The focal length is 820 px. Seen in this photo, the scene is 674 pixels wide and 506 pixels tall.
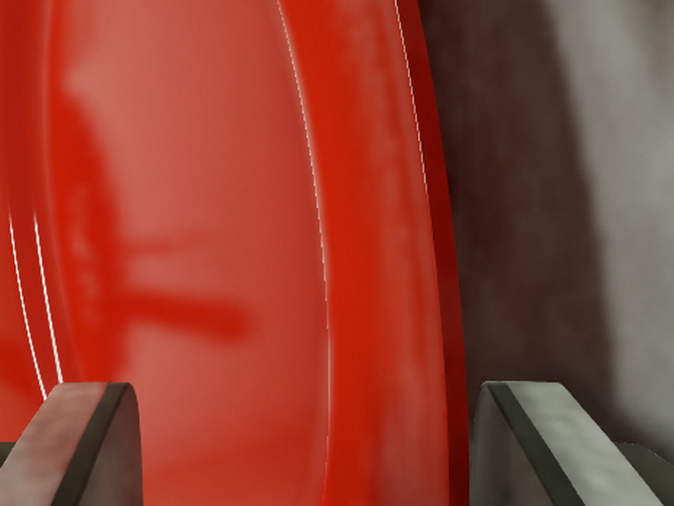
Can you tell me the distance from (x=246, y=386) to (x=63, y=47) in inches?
4.60

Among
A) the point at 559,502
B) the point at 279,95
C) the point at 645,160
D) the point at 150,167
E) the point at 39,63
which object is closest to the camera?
the point at 559,502

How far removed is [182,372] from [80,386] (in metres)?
0.098

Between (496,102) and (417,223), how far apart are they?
3.1cm

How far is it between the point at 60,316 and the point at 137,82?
106mm

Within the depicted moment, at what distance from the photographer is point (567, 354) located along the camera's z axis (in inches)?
3.34

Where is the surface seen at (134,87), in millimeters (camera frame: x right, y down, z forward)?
(-42, -34, 167)

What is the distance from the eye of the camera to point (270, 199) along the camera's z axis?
0.124m

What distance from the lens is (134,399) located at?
0.239 ft

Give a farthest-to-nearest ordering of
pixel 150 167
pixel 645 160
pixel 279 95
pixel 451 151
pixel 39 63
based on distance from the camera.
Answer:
1. pixel 39 63
2. pixel 150 167
3. pixel 279 95
4. pixel 451 151
5. pixel 645 160

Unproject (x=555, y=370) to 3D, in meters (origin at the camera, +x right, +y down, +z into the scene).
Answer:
(0.022, 0.012, 0.086)

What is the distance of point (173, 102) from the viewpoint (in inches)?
5.92

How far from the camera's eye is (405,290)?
0.066 metres

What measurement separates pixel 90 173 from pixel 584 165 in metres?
0.150

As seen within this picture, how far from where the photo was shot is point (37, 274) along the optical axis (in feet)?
0.825

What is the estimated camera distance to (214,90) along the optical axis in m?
0.135

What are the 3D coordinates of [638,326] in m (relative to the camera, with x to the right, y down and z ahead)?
(0.027, 0.006, 0.077)

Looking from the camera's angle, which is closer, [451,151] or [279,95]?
[451,151]

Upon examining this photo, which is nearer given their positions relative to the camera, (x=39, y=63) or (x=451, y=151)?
(x=451, y=151)

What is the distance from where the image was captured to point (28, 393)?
0.820ft

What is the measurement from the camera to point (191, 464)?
0.169 metres
